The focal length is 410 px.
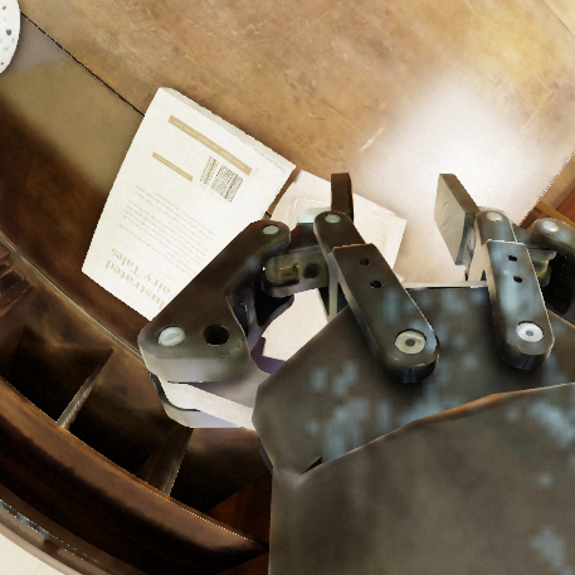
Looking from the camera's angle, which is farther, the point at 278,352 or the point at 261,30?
the point at 278,352

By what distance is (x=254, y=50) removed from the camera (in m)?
0.299

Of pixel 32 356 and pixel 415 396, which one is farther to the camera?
pixel 32 356

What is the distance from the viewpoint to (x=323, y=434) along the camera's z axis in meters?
0.068

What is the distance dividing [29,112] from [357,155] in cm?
32.7

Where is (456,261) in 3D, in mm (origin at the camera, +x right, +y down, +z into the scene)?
(59, -8, 137)

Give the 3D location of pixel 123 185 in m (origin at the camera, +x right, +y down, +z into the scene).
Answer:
(-0.144, -0.083, 0.332)

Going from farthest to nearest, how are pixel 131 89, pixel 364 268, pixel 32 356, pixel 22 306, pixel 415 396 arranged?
pixel 32 356 → pixel 22 306 → pixel 131 89 → pixel 364 268 → pixel 415 396

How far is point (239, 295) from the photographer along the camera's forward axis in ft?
0.336

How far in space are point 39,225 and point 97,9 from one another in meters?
0.228

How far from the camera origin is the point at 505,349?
2.87 inches

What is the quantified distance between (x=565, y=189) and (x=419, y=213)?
1.049 m

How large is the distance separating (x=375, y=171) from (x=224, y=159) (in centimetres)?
12.7

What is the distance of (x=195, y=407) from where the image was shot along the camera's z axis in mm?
91

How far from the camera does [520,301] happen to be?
0.080 m

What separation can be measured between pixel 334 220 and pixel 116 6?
1.069ft

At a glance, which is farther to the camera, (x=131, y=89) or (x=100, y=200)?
(x=100, y=200)

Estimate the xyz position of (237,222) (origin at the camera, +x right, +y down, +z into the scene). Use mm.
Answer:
(-40, -51, 324)

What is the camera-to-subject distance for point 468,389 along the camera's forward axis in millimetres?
71

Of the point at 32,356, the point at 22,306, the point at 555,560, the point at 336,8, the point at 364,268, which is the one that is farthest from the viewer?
the point at 32,356

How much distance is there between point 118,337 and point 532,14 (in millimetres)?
540

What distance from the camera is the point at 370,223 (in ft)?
1.125

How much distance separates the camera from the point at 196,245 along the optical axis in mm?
344
